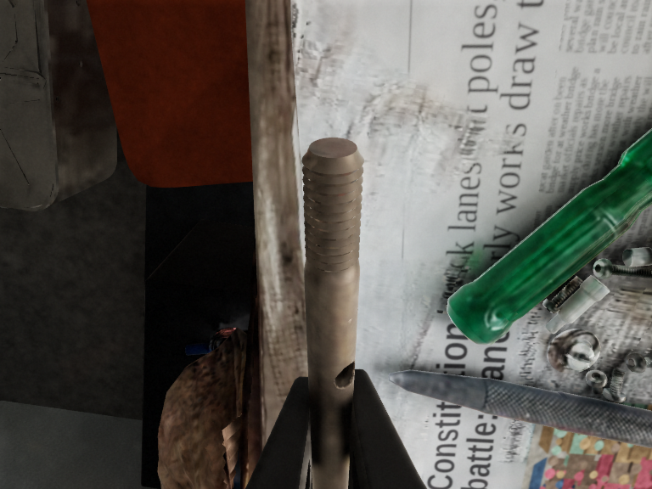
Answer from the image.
Question: Determine if the white plastic spacer is positioned left of the end effector. Reply YES or NO.
Answer: NO

Question: Distance from the end of the fingers to the grey knurled punch, please.
Answer: 0.105 m

Question: Tell me which way, left or right, the TCP should go for the screw at 552,305.
Answer: right

Question: Is the wide silver screw at 582,346 or the green handled screwdriver nearer my end effector?
Answer: the green handled screwdriver

Question: Does the end effector need a leftward or rightward shift to align with the white plastic pin?
Answer: right

